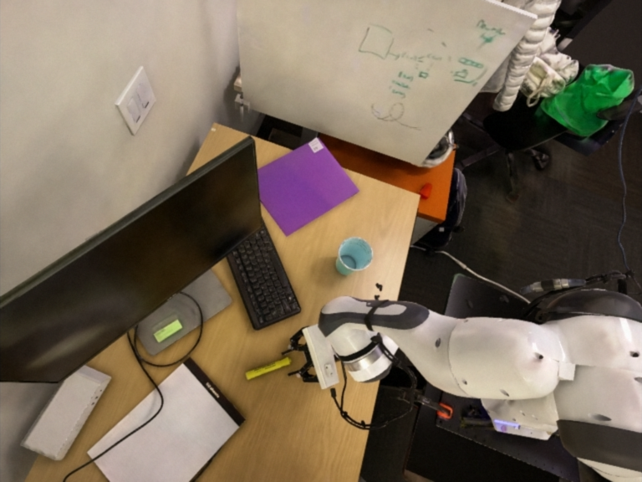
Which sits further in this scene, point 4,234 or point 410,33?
point 410,33

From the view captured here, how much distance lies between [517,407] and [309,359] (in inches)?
20.05

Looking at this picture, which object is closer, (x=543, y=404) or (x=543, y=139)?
(x=543, y=404)

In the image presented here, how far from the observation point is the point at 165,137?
1038 mm

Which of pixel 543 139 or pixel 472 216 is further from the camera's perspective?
pixel 472 216

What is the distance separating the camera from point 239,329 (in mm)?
976

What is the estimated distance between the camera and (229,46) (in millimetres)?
1261

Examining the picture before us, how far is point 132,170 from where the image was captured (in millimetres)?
923

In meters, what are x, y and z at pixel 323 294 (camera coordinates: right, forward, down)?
(0.009, 1.046, 0.155)

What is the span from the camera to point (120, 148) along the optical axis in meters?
0.840

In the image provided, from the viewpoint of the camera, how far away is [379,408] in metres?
1.688

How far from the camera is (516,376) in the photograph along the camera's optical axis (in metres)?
0.429

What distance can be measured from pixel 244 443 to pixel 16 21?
0.924 meters

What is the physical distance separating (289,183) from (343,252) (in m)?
0.280

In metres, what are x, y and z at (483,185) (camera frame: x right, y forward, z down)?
(1.004, 2.217, -0.343)

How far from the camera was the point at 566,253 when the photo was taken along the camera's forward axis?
214.6 centimetres

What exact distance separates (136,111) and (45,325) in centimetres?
51.9
